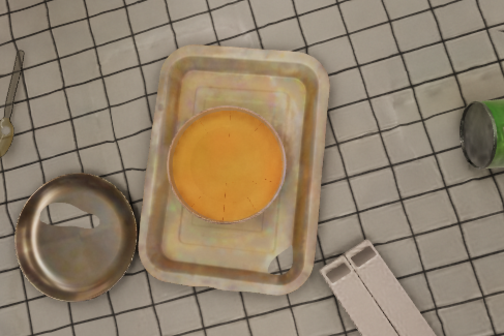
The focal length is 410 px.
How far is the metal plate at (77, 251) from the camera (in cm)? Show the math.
Real size ≈ 14.0 cm
Opposite edges: (30, 283), (121, 192)
Apparent size = sqrt((121 - 30)^2 + (283 - 192)^2) = 129 px
Depth = focal length * real size / apparent size = 410 * 14.0 / 129 = 44.5 cm
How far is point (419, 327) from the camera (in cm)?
40.0
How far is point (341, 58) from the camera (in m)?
0.456
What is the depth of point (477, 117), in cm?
39.9
